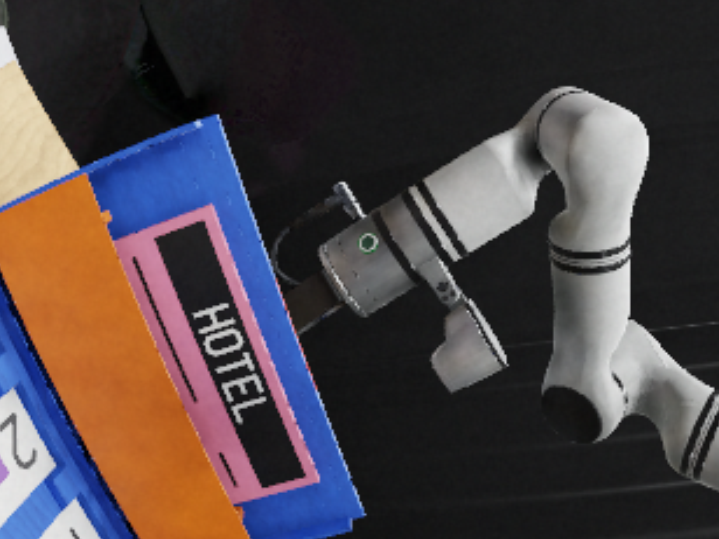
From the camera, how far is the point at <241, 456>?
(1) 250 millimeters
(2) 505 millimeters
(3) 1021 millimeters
1
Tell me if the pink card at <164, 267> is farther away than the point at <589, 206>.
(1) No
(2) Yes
1
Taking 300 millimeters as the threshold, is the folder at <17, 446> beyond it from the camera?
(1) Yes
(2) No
2
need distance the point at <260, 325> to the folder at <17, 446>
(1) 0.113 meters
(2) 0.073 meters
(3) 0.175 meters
1
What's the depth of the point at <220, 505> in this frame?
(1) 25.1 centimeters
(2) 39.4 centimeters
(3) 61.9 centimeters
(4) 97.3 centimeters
1
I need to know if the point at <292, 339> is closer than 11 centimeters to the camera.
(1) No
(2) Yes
1
